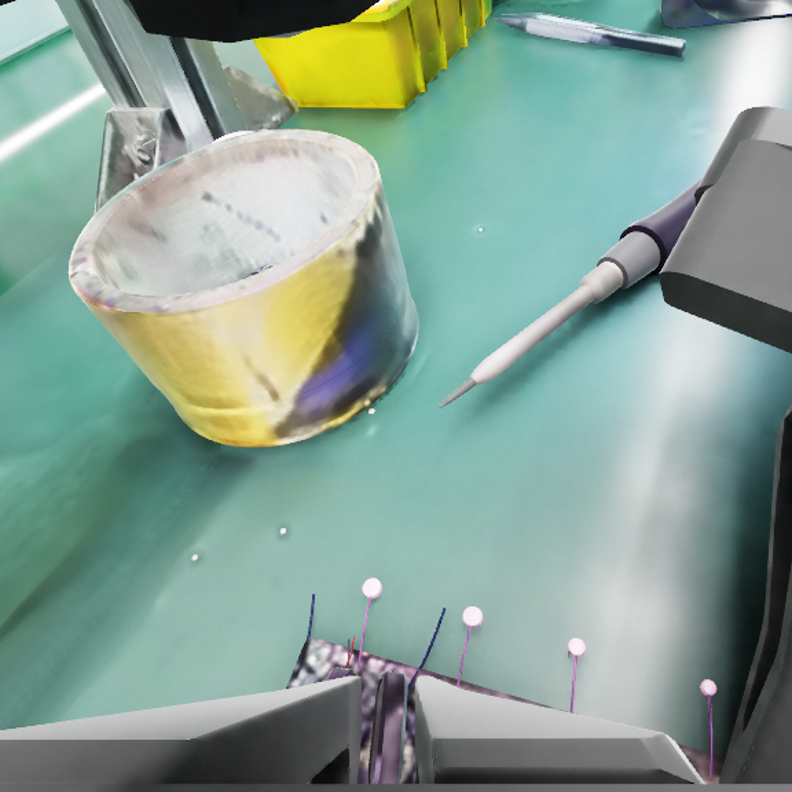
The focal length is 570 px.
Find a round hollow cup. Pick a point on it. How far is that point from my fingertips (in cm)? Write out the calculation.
Where the fingertips would meet: pixel (389, 711), depth ≈ 11.0 cm
Round hollow cup: pixel (204, 301), depth ≈ 13.5 cm
Forward = object depth − fingertip depth = 13.5 − 11.0 = 2.5 cm
Right of the fingertips ≈ -4.6 cm
Down from the fingertips ≈ -8.3 cm
Straight-line distance = √(forward² + right² + down²) = √(2.5² + (-4.6)² + (-8.3)²) = 9.8 cm
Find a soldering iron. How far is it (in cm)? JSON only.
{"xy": [651, 238], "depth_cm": 18.6}
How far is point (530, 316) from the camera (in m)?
0.197
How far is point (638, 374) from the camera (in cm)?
17.3
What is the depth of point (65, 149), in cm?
37.2
